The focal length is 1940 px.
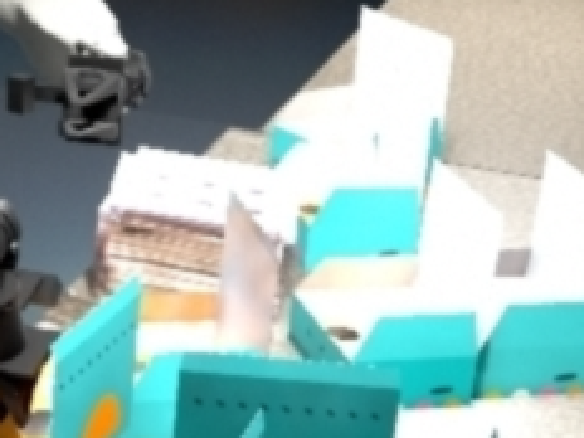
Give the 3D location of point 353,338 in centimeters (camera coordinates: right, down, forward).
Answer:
(7.3, 14.2, 231.7)

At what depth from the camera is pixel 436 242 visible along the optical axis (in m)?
2.261

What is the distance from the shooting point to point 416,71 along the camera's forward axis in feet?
9.290

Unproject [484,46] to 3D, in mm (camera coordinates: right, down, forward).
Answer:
(345, -311, 3614)

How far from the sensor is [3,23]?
2444mm

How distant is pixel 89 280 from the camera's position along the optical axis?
240.8 cm

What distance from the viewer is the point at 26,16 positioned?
2.382 m

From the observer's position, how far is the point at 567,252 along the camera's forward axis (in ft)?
7.528

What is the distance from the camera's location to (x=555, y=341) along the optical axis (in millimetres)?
2199

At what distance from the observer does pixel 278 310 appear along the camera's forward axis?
2343mm

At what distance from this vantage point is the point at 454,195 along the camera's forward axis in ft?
7.281

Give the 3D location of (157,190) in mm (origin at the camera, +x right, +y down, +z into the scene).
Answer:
(-164, -36, 2376)
